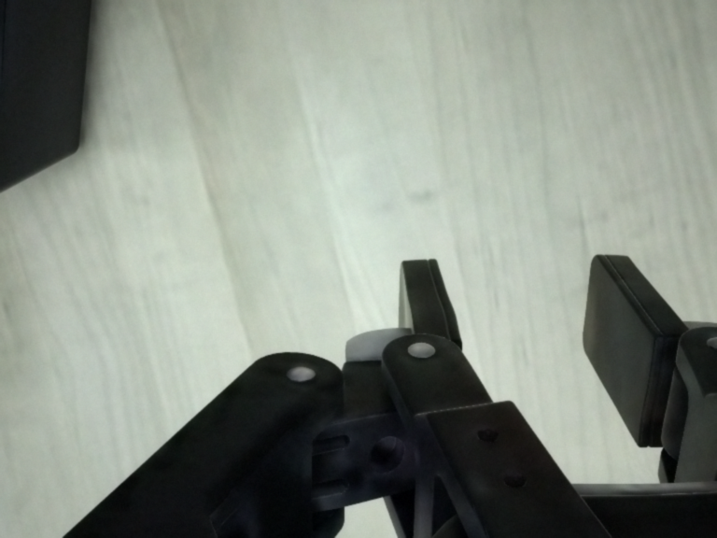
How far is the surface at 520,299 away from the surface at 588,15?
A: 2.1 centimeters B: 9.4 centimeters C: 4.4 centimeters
B
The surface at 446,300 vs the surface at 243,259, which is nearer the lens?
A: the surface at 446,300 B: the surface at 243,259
A
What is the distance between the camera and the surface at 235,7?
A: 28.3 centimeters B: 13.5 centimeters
A
